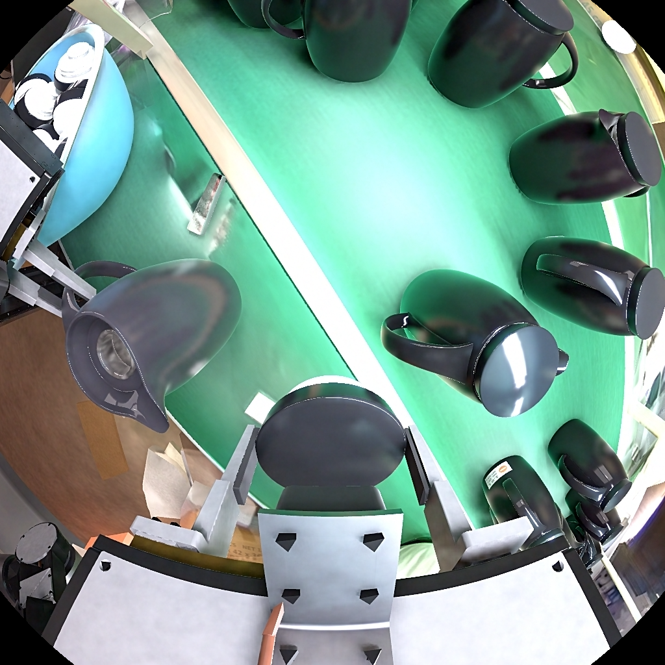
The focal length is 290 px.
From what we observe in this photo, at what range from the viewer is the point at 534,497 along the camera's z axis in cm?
36.6

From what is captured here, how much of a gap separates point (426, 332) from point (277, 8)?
0.454 m

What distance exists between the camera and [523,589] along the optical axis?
0.044 meters

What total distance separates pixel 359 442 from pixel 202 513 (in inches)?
3.03

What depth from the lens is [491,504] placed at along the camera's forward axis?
17.34 inches

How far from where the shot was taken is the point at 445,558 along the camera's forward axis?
7.8 cm

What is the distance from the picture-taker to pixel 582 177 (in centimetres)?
19.7

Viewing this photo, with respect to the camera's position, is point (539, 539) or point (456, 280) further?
point (539, 539)

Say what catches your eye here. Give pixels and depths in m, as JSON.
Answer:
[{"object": "lidded kettle", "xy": [580, 159], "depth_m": 0.184}, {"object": "lid", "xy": [293, 446], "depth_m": 0.130}, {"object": "open kettle", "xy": [119, 353], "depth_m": 0.218}]

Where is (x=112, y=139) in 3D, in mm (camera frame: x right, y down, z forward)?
(-272, -238, 227)

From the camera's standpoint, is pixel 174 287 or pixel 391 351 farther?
pixel 391 351

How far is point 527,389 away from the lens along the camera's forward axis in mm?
186

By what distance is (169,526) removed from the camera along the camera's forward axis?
0.070 metres

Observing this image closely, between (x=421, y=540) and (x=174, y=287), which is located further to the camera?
(x=421, y=540)

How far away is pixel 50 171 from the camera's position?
9.6cm

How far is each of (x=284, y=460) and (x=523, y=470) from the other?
530mm

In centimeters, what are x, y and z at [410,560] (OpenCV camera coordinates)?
(16.9, 49.0, 47.5)

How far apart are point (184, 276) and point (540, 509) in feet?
2.005
